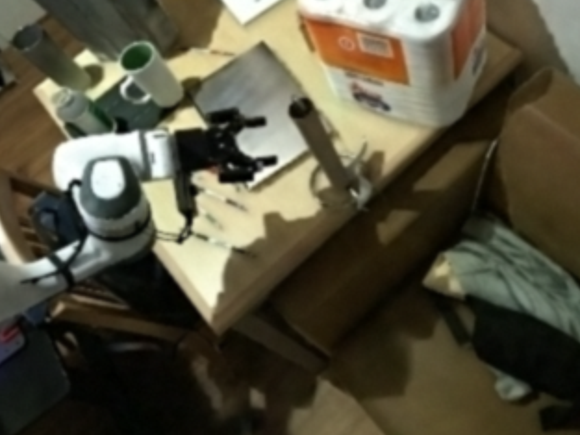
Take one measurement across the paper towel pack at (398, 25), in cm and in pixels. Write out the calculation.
Real size ≈ 39.0 cm
Endpoints: (298, 8), (485, 41)
Apparent size = √((485 - 298)² + (41 - 8)²) = 190 px
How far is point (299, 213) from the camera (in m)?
1.252
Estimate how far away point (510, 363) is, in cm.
127.6
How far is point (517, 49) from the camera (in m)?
1.335
